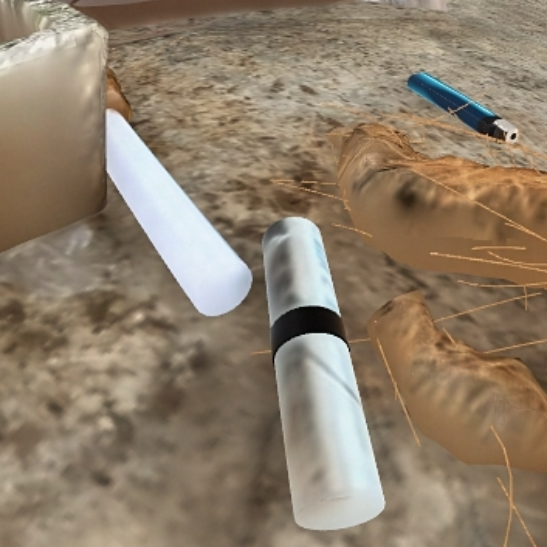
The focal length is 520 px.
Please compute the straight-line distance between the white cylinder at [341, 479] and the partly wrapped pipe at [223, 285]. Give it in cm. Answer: 6.8 centimeters.
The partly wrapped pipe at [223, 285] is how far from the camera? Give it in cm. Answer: 14.4 centimeters.
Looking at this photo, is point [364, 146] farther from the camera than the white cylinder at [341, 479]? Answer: Yes.
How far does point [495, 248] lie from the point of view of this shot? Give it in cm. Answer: 12.6 centimeters.
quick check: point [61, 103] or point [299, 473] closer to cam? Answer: Point [299, 473].
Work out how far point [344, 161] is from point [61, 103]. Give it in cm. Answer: 9.8 centimeters.
